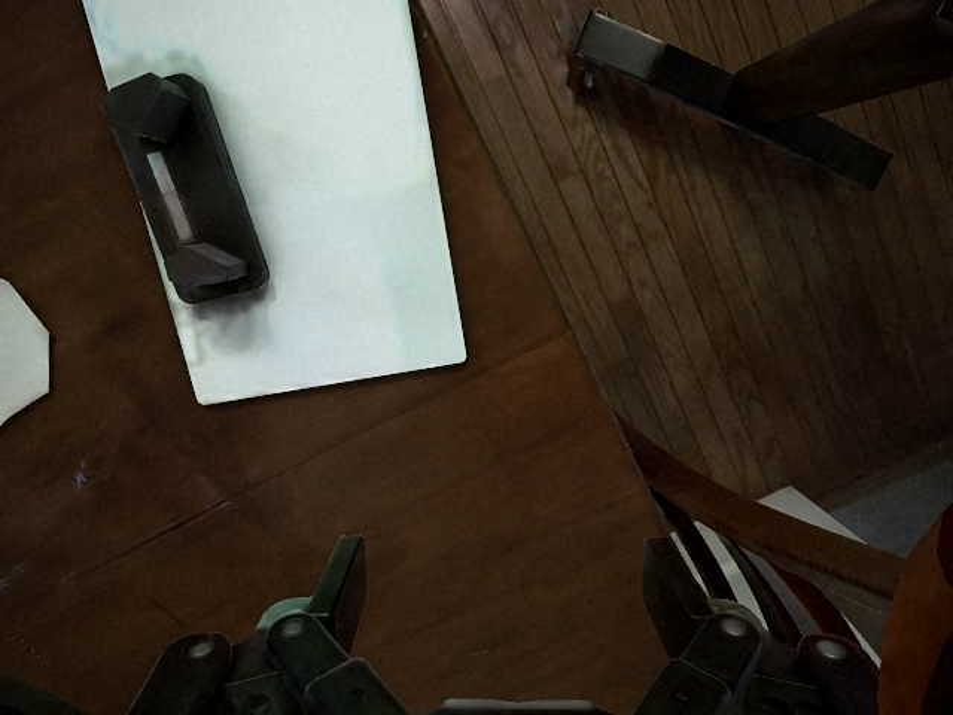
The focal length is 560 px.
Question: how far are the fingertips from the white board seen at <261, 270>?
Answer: 27.3 cm

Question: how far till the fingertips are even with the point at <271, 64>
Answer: 22.8 cm

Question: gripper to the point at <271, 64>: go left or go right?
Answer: left

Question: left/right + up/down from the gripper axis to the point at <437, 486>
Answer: left by 3.9 cm; down by 9.8 cm

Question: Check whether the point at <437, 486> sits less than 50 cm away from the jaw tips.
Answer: yes

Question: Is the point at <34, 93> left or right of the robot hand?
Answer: left

